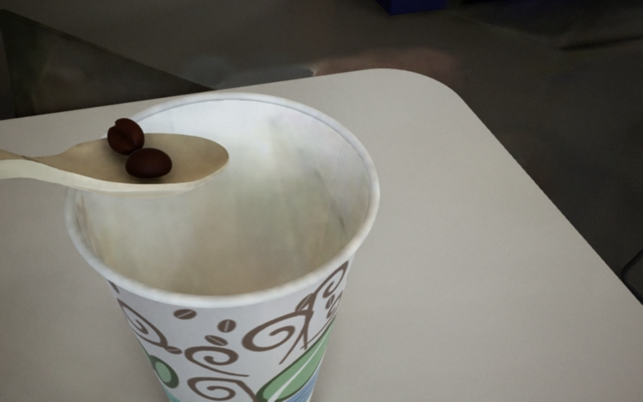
[INFO] pixel (294, 53) z-depth: 1881 mm
[INFO] range pixel (143, 163) to pixel (80, 195): 37 mm
[INFO] closest between pixel (166, 334) and pixel (62, 99): Pixel (166, 334)
